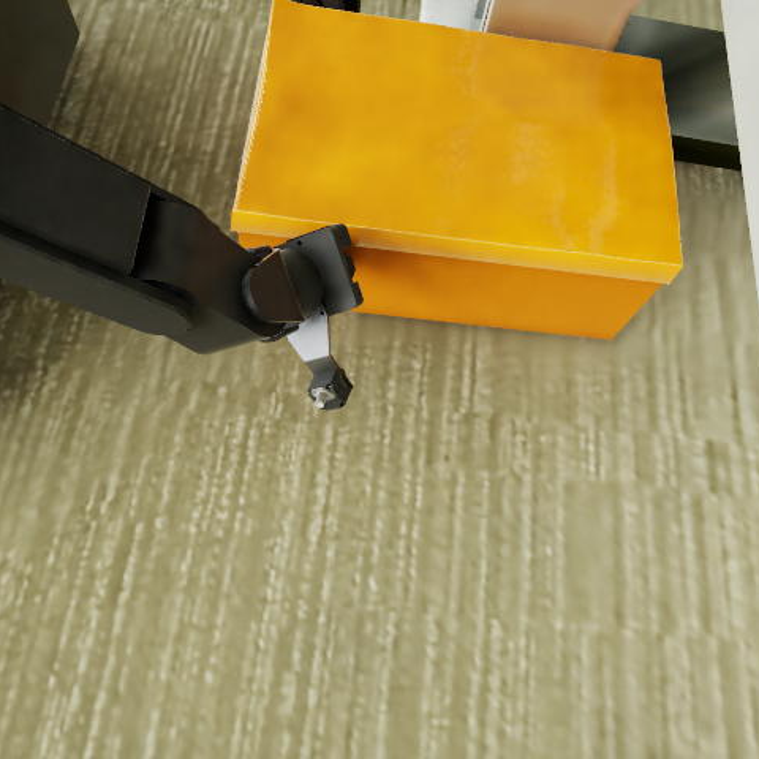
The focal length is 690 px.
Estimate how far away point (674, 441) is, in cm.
73.7
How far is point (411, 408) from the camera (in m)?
0.709
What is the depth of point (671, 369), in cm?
76.9
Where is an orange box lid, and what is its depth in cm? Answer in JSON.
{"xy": [535, 127], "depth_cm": 65.3}
